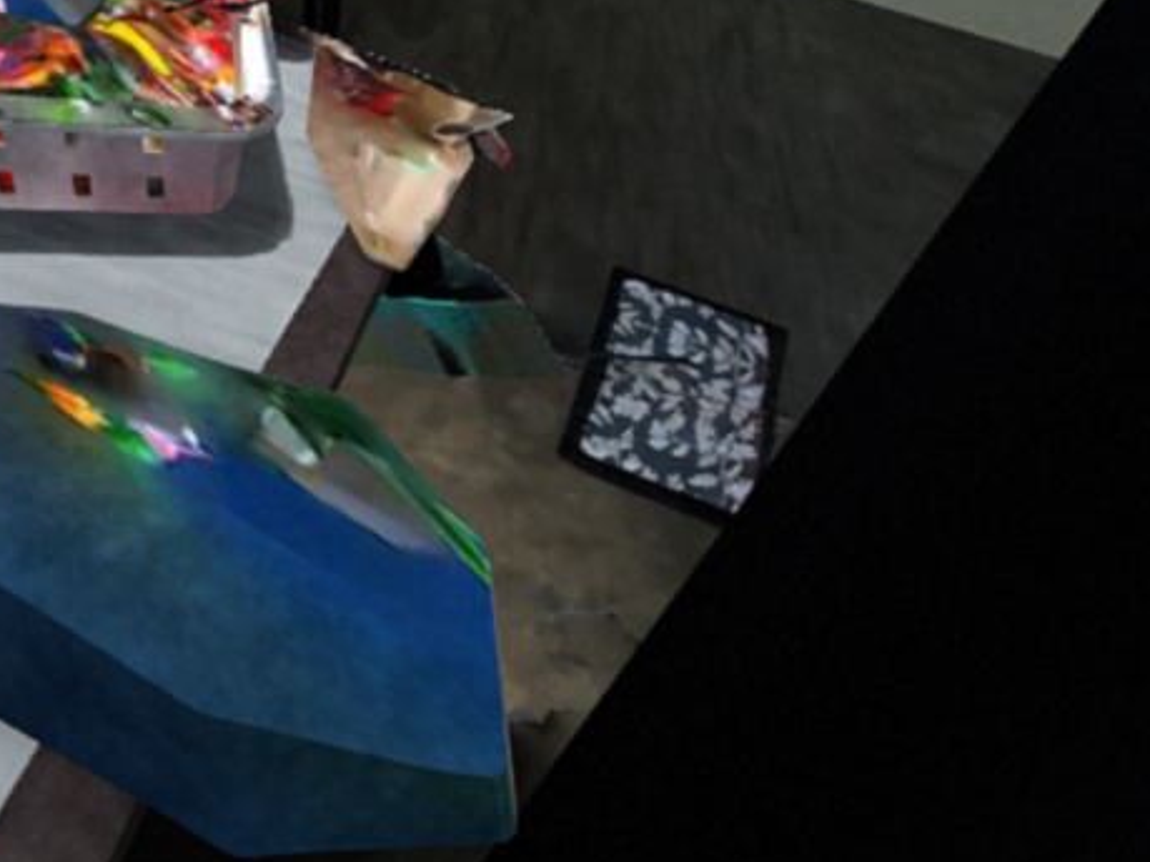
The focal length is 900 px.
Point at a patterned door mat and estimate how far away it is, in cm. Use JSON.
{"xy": [662, 397], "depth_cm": 144.5}
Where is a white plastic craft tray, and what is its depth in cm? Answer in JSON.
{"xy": [194, 161], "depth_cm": 46.5}
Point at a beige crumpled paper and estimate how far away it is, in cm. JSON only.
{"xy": [387, 169], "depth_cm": 55.1}
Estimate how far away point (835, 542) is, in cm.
19.1
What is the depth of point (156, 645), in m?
0.309
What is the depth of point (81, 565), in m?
0.319
